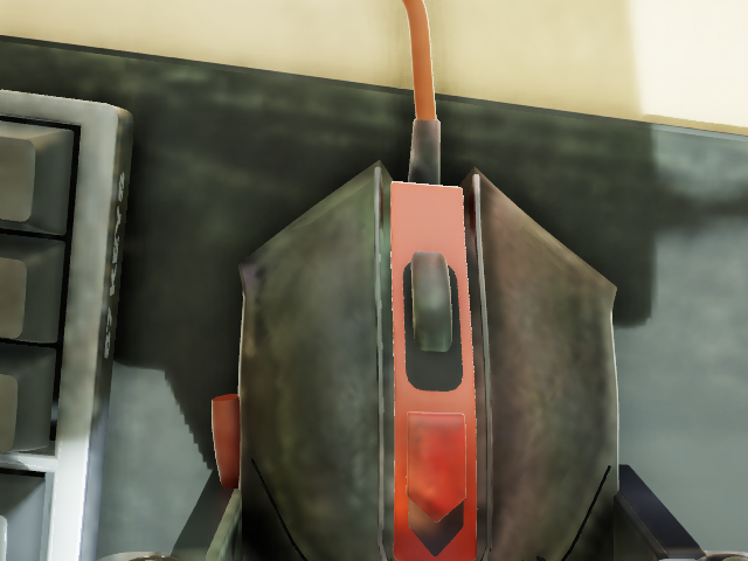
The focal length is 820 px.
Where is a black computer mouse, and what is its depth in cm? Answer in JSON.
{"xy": [399, 353], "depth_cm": 12.3}
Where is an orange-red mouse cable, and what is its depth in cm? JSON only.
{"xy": [421, 54], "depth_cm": 13.8}
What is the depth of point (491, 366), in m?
0.124
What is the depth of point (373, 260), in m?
0.129
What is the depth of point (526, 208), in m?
0.158
